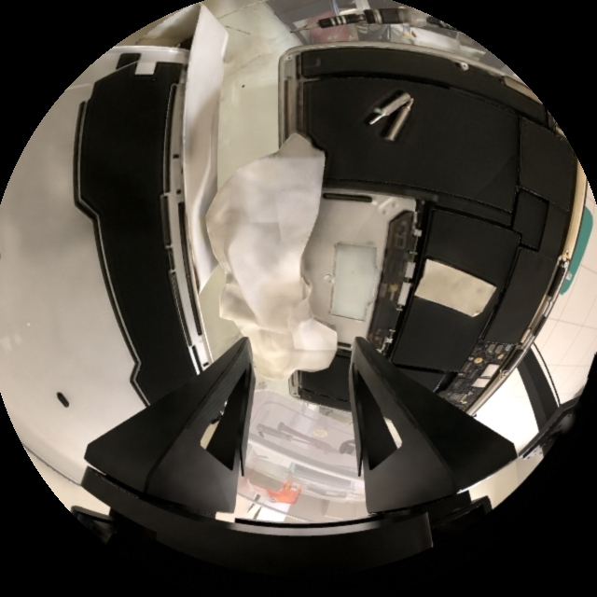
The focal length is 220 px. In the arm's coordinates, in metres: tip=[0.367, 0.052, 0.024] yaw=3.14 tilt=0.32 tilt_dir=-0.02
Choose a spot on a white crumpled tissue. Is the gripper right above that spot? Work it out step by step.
White crumpled tissue: at (252, 212)
Going straight down, the gripper lands at: (326, 291)
Gap right in the picture ≈ -0.043 m
Gap up in the picture ≈ 0.053 m
Picture right, in the arm's axes = (cos(yaw), sin(yaw)) = (cos(3.14), sin(3.14)) = (-1.000, 0.002)
Picture up, in the arm's axes = (-sin(yaw), cos(yaw)) = (-0.002, -1.000)
Move = gap right × picture right + gap up × picture up = -0.043 × (-1.000, 0.002) + 0.053 × (-0.002, -1.000) = (0.043, -0.053) m
Target = tip + move = (0.367, 0.052) + (0.043, -0.053) = (0.410, -0.001) m
Length of the move = √(0.043² + (-0.053)²) = 0.068 m
Lined up (within 0.02 m)? 0.068 ≥ 0.02, so no
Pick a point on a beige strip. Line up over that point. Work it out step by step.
Beige strip: at (456, 288)
Going straight down, the gripper lands at: (326, 291)
Gap right in the picture ≈ 0.082 m
Gap up in the picture ≈ 0.020 m
Picture right, in the arm's axes = (cos(yaw), sin(yaw)) = (cos(3.14), sin(3.14)) = (-1.000, 0.002)
Picture up, in the arm's axes = (-sin(yaw), cos(yaw)) = (-0.002, -1.000)
Move = gap right × picture right + gap up × picture up = 0.082 × (-1.000, 0.002) + 0.020 × (-0.002, -1.000) = (-0.082, -0.020) m
Target = tip + move = (0.367, 0.052) + (-0.082, -0.020) = (0.285, 0.032) m
Length of the move = √((-0.082)² + (-0.020)²) = 0.084 m
Lined up to begin with (within 0.02 m)? 0.084 ≥ 0.02, so no
